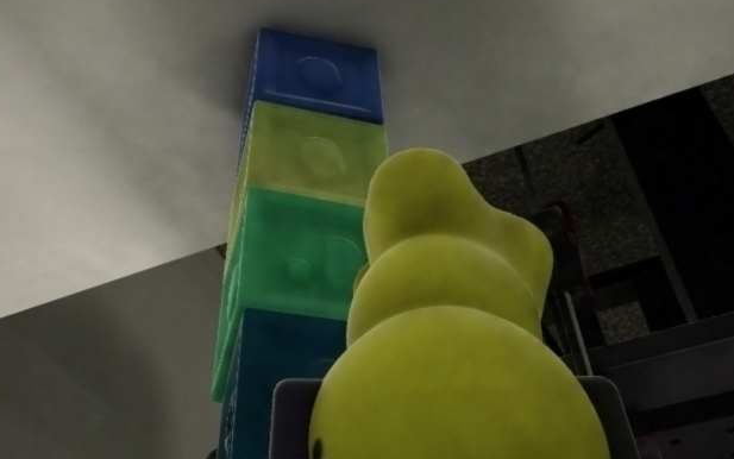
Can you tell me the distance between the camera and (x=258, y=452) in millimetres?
196

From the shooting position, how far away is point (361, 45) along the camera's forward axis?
1.152 ft

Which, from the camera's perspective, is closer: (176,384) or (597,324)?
(597,324)

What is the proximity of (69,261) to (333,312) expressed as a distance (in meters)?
0.262

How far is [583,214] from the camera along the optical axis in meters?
1.324

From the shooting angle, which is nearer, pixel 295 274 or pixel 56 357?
pixel 295 274

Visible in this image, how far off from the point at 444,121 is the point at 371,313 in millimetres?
286

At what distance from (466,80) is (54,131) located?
0.660 feet

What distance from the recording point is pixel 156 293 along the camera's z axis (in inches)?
45.10

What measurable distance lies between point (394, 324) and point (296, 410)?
16 millimetres

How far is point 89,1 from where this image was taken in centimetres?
33.0

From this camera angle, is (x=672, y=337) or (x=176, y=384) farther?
(x=176, y=384)

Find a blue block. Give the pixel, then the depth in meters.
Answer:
(343, 69), 0.337 meters

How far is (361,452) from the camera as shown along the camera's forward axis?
0.082 metres

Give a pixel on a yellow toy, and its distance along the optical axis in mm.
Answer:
[438,277], 106 mm

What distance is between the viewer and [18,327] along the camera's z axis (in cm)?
84.3

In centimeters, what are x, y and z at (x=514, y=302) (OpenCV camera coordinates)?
(2.1, 1.0, 11.0)

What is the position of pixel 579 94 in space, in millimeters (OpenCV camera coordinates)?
(101, -64, 376)

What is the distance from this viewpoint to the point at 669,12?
13.66 inches
